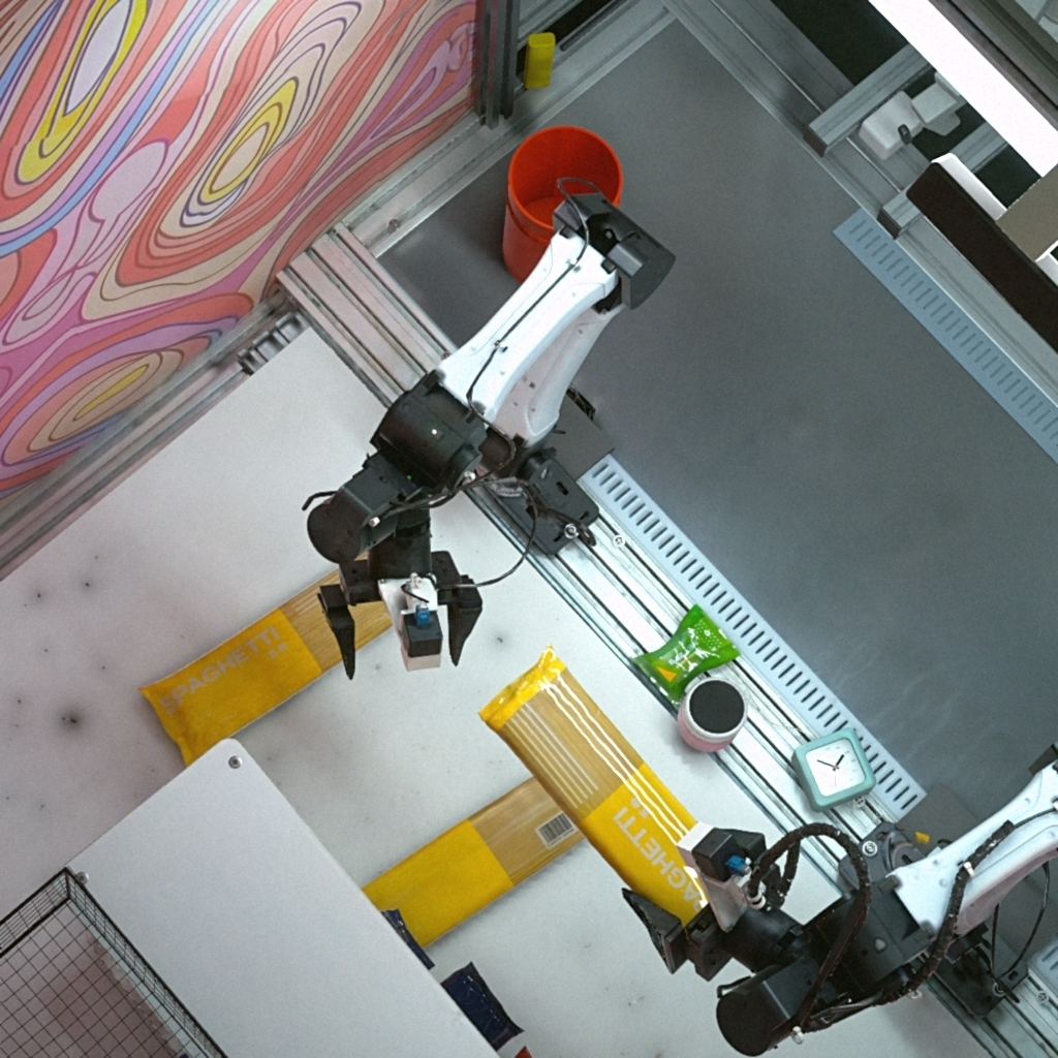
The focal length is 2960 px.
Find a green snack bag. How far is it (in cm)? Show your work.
Location: (684, 648)
Edges: (655, 684), (719, 628)
Size in the image = sqrt((719 - 655)^2 + (684 - 628)^2) = 85 px
True size: about 8.6 cm
Distance = focal length * true size / size in the image = 2960 * 8.6 / 85 = 299.5 cm
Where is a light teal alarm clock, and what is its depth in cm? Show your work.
Location: (831, 755)
Edges: (820, 737), (847, 802)
Size in the image = sqrt((847 - 820)^2 + (802 - 737)^2) = 70 px
True size: about 6.8 cm
Distance = focal length * true size / size in the image = 2960 * 6.8 / 70 = 287.5 cm
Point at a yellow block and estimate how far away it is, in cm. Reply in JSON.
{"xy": [534, 54], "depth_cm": 300.7}
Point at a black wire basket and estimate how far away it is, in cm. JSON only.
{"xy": [42, 887], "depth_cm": 237.0}
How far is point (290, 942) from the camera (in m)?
2.464
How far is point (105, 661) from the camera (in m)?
2.883
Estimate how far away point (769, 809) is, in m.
2.875
